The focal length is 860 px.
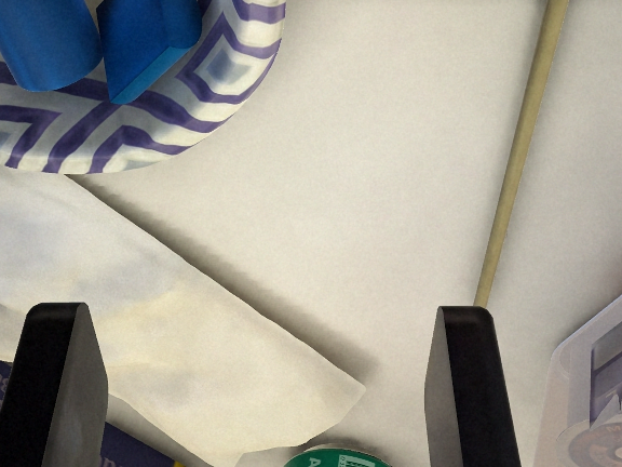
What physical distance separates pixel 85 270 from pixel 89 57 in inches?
4.31

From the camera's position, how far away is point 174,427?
40.4 cm

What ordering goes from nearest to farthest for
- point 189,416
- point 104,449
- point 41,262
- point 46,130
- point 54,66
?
point 54,66 < point 46,130 < point 41,262 < point 189,416 < point 104,449

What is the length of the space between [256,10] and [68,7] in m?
0.061

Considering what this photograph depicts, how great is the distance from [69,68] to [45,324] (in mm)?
162

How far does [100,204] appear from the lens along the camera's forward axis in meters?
0.325

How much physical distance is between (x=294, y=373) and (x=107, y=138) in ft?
0.478

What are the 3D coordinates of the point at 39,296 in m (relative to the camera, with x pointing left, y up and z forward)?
(0.109, -0.025, 0.345)

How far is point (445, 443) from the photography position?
0.106 m

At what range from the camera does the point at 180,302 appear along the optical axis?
0.343 metres

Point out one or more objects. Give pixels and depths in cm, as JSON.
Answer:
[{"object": "wooden stick", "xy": [527, 109], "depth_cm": 26.9}]

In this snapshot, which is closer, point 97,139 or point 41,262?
point 97,139

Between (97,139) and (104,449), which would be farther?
(104,449)

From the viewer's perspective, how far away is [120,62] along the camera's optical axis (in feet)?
0.823

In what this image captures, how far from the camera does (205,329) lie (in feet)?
1.177

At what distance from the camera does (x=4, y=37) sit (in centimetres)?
24.5

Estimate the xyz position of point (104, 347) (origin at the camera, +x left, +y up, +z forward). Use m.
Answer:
(0.088, -0.048, 0.364)

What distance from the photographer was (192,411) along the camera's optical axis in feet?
1.276
